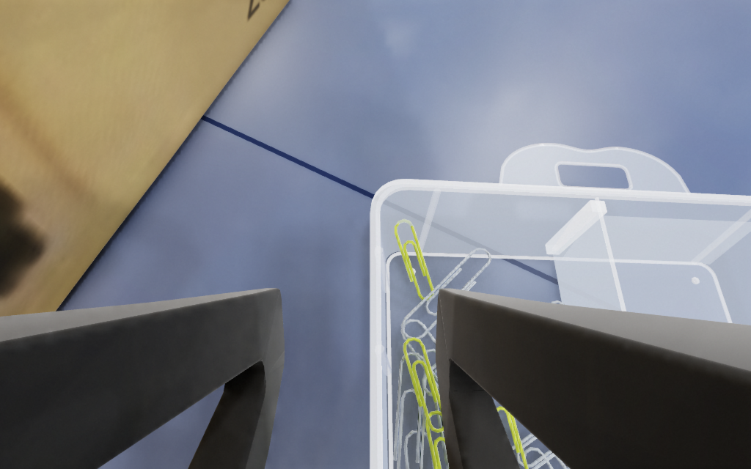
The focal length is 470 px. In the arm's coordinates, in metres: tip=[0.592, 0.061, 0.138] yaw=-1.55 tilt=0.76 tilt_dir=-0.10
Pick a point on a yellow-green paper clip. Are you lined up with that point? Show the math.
Yellow-green paper clip: at (521, 449)
Where the gripper would land, going straight down: (339, 387)
Offset right in the image ~ 0.058 m
Offset up in the image ~ -0.019 m
Image right, in the arm's axes = (cos(yaw), sin(yaw)) = (cos(-1.55), sin(-1.55)) = (0.021, -1.000)
Image up, in the arm's axes = (-sin(yaw), cos(yaw)) = (1.000, 0.021)
Move = offset right * image right + offset up * image up = 0.058 * (0.021, -1.000) + (-0.019) * (1.000, 0.021) = (-0.018, -0.058) m
Goal = tip + move = (0.592, 0.061) + (-0.018, -0.058) = (0.574, 0.003) m
Distance to move = sqrt((-0.018)**2 + (-0.058)**2) = 0.061 m
Lined up (within 0.02 m)? 0.061 >= 0.02, so no
